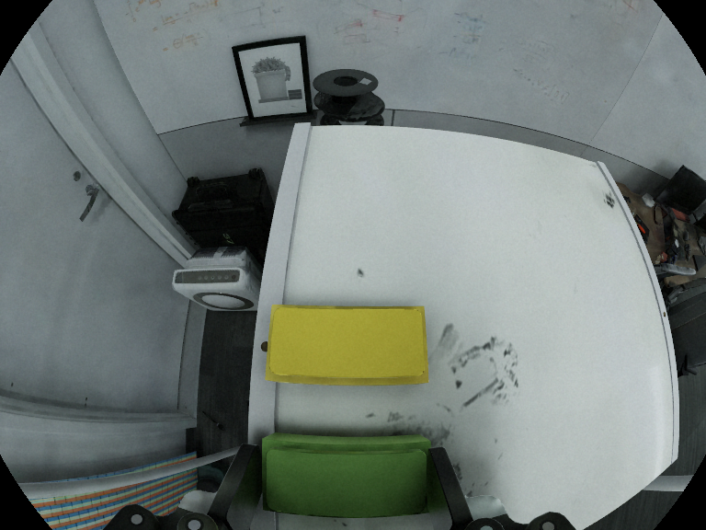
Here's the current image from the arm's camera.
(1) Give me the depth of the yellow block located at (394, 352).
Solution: 9.8 cm
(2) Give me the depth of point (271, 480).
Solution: 7.6 cm
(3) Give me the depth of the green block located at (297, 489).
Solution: 7.5 cm
